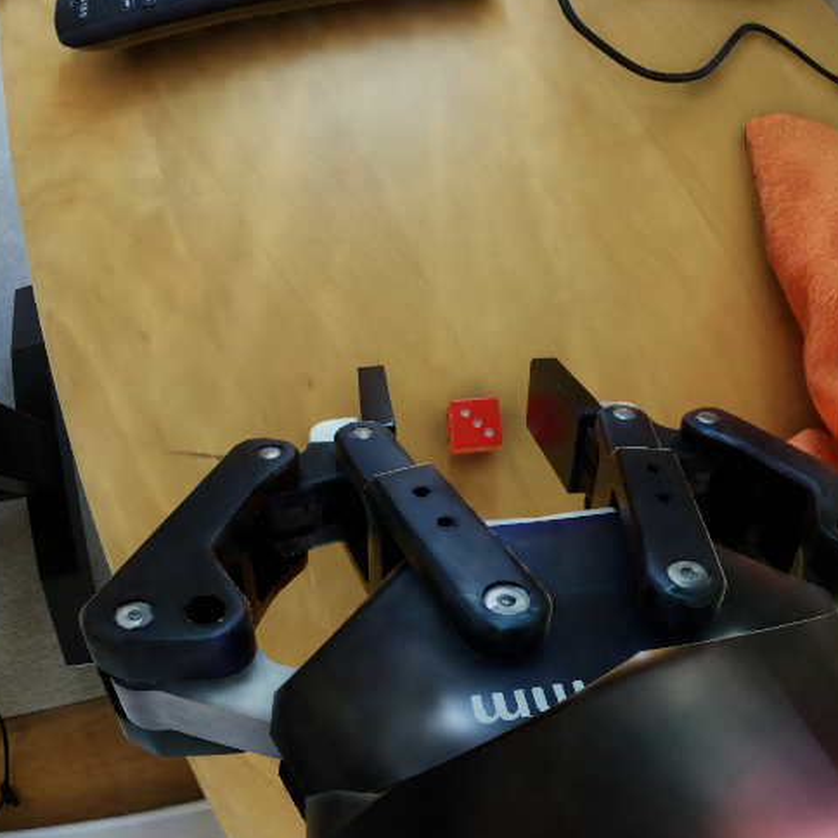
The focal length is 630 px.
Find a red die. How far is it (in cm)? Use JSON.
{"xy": [480, 414], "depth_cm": 19.2}
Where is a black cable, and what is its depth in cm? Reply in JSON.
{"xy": [702, 73], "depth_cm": 23.5}
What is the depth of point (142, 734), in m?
0.077
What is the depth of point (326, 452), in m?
0.128
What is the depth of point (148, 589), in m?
0.080
